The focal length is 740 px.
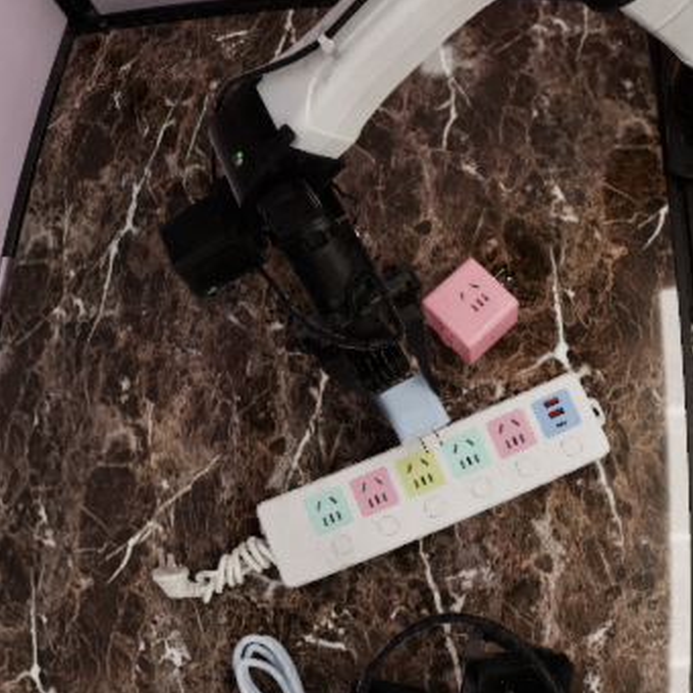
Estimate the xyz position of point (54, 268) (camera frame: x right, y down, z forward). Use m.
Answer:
(-0.323, -0.083, 0.775)

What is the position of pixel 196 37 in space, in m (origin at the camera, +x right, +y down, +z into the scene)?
(-0.188, -0.365, 0.829)

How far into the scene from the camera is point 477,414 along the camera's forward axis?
0.62m

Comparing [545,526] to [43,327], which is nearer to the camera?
[545,526]

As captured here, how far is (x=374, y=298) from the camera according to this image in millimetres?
534

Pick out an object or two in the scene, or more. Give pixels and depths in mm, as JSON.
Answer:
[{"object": "small blue block", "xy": [406, 400], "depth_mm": 578}, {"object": "white power strip", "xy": [384, 490], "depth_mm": 618}, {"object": "pink cube plug", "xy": [471, 312], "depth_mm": 615}]

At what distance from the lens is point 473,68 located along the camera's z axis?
2.458 ft

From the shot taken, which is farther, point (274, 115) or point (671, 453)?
point (671, 453)

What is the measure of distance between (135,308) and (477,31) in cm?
47.3

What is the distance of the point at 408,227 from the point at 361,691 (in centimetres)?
44.1

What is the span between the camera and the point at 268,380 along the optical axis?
696 millimetres

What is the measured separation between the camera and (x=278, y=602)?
63.8cm

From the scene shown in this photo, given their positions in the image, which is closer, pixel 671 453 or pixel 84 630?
pixel 671 453

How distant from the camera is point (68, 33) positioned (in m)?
0.90

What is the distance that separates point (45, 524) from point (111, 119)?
456mm

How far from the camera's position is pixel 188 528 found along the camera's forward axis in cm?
67.1

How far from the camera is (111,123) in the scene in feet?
2.68
